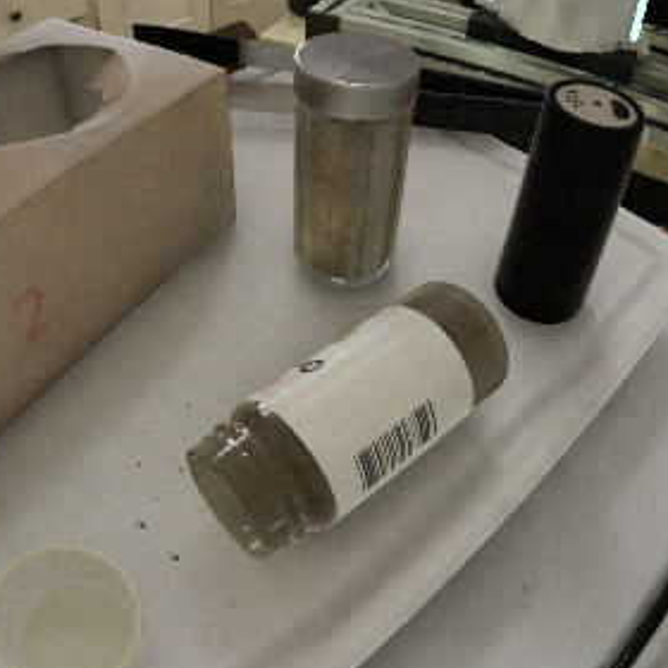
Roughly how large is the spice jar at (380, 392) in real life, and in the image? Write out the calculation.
Real size ~ 10.6 cm
Opposite edges: (217, 516), (488, 312)
Size in the image = sqrt((488 - 217)**2 + (516 - 312)**2) = 339 px
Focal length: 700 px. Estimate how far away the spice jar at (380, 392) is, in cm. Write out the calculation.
Depth = focal length * real size / size in the image = 700 * 10.6 / 339 = 21.9 cm
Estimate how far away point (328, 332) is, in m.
0.27
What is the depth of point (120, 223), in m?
0.24
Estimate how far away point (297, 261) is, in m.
0.30
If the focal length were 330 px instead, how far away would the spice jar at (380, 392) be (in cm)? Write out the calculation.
Depth = focal length * real size / size in the image = 330 * 10.6 / 339 = 10.3 cm
